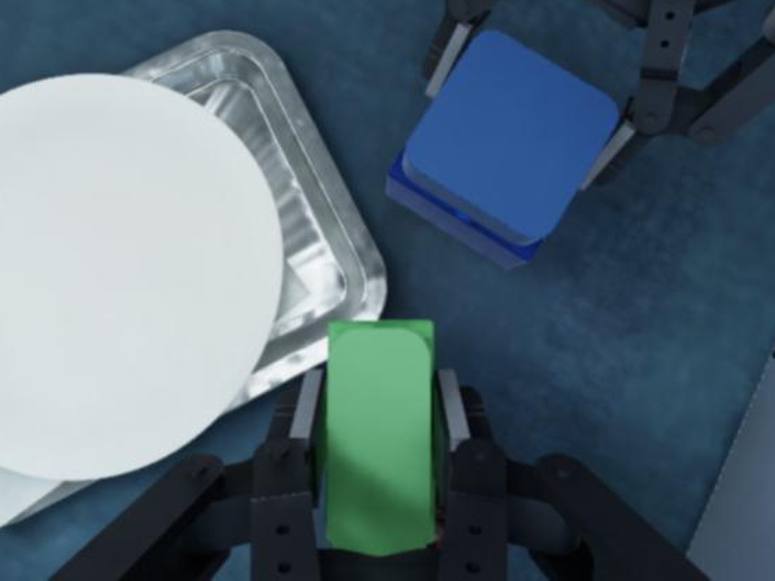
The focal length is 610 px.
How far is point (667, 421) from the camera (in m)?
0.331
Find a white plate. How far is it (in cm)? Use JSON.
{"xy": [139, 189], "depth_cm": 33.2}
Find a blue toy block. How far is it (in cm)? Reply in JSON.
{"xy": [483, 146], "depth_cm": 21.4}
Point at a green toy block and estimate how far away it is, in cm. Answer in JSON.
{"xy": [359, 489], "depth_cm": 15.9}
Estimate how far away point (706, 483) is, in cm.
32.7
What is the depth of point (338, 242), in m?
0.332
